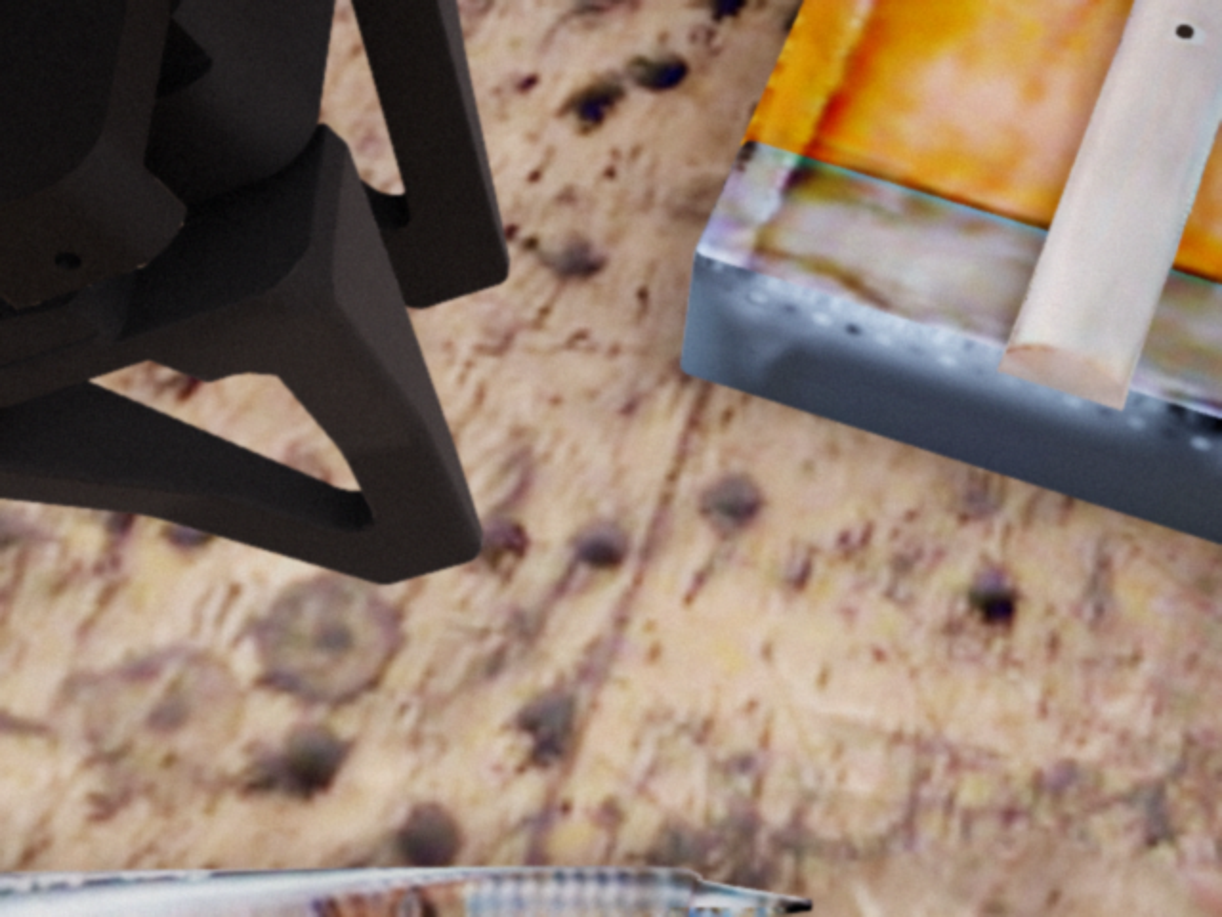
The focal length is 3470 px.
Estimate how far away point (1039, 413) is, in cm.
51.0
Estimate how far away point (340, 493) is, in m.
0.40
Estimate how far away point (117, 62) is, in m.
0.31
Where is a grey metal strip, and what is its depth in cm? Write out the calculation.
Location: (1093, 253)
Edge pixels: (1071, 172), (1189, 213)
Apparent size = √((1189 - 1071)² + (213 - 172)²) = 125 px
Real size ≈ 1.9 cm
Distance from the camera = focal length × real size / apparent size = 3470 × 1.9 / 125 = 52.7 cm
